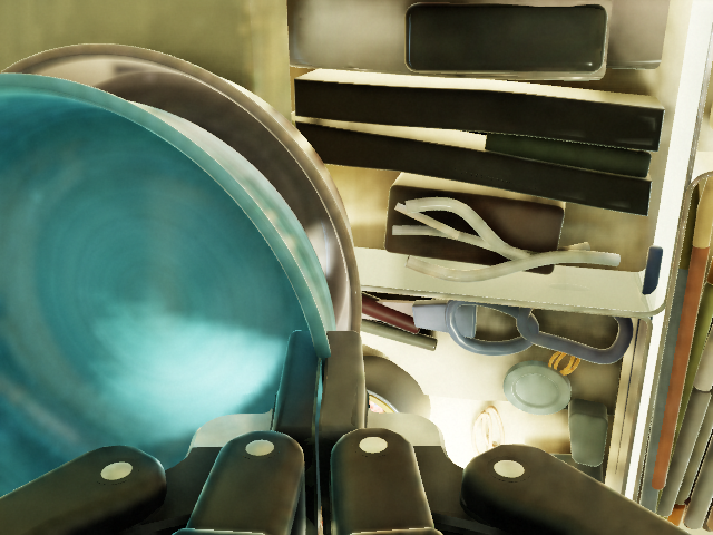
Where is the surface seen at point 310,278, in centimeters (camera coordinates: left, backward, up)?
(0.9, -14.2, -0.2)

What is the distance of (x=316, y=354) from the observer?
0.134m

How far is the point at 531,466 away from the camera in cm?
9.9

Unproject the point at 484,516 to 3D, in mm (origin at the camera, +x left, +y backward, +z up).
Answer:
(-16, -96, -32)

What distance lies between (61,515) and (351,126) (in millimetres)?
303

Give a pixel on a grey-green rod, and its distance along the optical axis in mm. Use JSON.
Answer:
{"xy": [388, 330], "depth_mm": 431}

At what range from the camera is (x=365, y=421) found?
0.392ft

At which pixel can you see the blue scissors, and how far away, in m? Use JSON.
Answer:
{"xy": [459, 323], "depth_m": 0.414}

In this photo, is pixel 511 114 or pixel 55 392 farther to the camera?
pixel 511 114

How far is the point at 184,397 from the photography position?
19.3 centimetres

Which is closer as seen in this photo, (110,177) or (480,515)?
(480,515)

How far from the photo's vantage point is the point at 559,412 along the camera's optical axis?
443 mm

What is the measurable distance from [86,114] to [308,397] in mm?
86

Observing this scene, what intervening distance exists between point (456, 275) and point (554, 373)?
98mm

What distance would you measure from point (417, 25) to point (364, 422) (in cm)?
23.5

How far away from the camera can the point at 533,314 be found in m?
0.407

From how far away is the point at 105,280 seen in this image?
0.614 feet

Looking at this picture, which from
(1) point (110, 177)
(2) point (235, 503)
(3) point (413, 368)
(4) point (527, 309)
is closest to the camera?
(2) point (235, 503)

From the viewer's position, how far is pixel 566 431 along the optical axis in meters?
0.447
